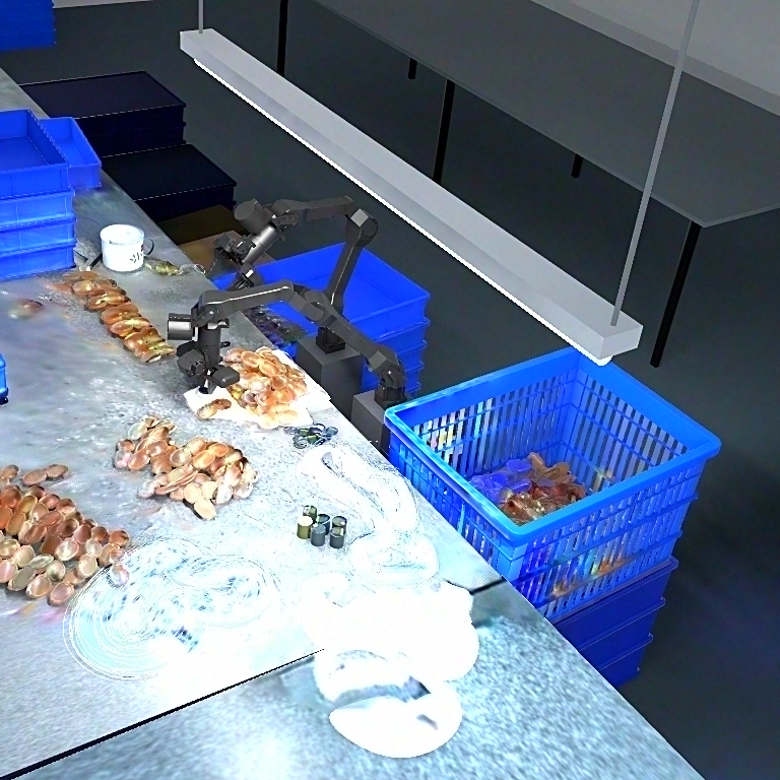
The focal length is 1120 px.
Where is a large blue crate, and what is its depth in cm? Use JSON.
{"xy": [700, 446], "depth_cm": 279.5}
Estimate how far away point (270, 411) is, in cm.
282.3
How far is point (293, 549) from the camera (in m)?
2.46
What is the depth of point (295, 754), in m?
2.03
